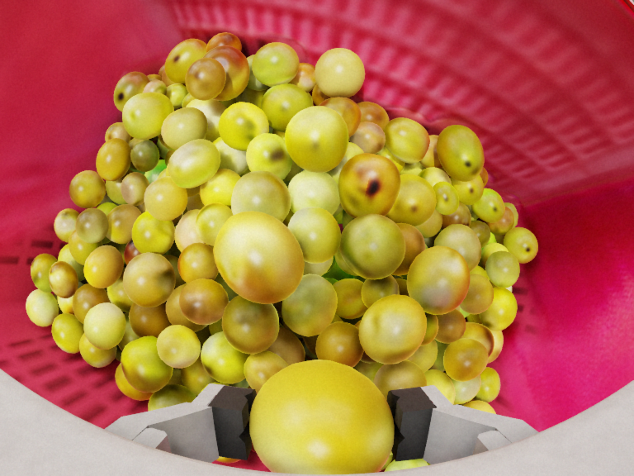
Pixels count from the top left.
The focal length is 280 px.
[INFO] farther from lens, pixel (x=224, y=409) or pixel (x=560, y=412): Pixel (x=560, y=412).
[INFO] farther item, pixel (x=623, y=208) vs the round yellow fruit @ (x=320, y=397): Pixel (x=623, y=208).
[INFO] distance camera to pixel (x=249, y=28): 18 cm.
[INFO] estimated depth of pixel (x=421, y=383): 15 cm.
